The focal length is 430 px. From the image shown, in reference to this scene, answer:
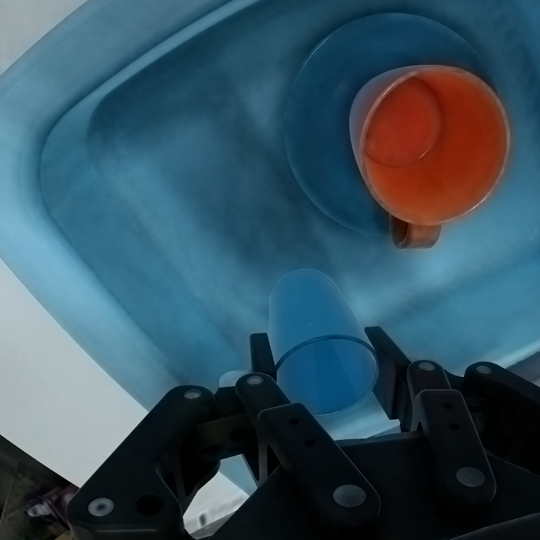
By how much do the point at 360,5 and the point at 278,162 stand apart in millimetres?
76

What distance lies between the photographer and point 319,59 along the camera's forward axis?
0.505ft

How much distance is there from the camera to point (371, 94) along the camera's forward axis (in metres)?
0.134

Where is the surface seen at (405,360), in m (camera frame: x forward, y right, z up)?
(0.135, 0.045, -0.029)

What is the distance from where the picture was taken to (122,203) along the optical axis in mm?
179

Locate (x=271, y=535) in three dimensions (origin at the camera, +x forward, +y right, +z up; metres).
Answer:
(0.068, 0.001, -0.047)

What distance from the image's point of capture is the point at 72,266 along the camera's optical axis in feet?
0.429

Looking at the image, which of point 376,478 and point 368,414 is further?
point 368,414

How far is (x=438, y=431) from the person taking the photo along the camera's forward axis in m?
0.087

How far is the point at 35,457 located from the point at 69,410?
90 mm

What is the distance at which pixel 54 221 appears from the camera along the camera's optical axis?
0.125 metres

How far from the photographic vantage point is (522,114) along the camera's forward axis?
17.6 centimetres

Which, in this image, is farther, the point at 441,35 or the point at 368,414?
the point at 368,414

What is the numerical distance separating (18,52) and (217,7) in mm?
142

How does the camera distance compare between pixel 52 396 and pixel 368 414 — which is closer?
pixel 368 414

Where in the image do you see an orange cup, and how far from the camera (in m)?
(451,156), 0.168 m

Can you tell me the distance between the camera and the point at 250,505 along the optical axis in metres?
0.076

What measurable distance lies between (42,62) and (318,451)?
0.119m
